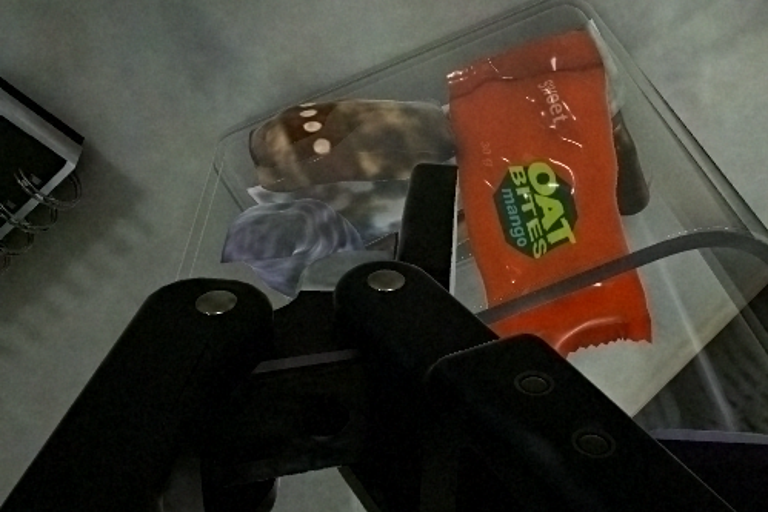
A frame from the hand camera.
Along its own axes, the gripper should go toward pixel 182,248 by 14.3 cm to the left and 9.9 cm down.
Looking at the brown packet at 297,126 and the black notebook, the one closer to the robot's fingers is the brown packet.
To bring the tool in line with pixel 73,152, nudge it left.
Counting only the direction the gripper points, pixel 73,152 is ahead of the jaw tips by 15.0 cm.
The axial distance from the jaws to pixel 182,248 is 17.2 cm.
